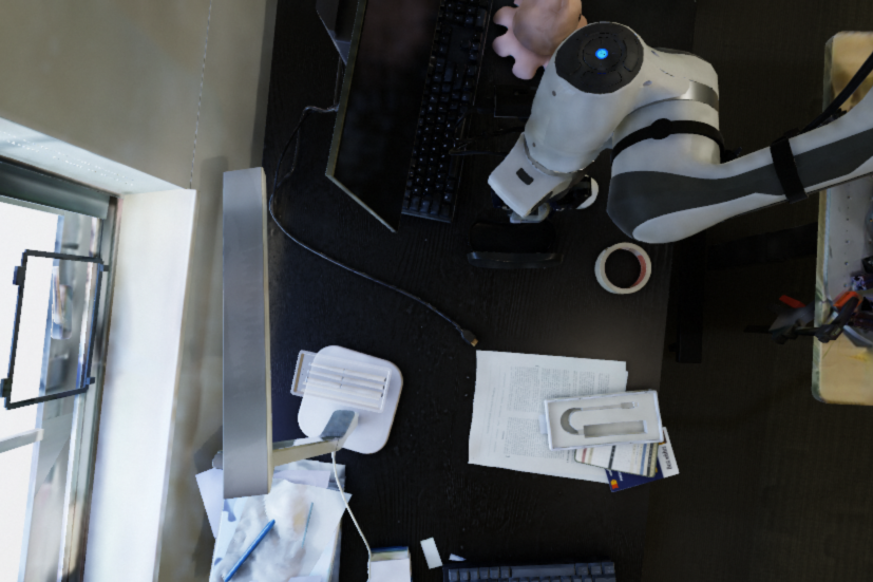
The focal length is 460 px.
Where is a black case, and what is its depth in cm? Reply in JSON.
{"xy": [520, 238], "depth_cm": 86.4}
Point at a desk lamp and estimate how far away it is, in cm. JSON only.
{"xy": [358, 427], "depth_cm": 86.6}
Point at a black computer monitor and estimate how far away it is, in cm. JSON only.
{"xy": [375, 166], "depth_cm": 59.5}
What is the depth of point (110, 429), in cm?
84.5
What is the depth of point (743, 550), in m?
1.563
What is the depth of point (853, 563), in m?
1.551
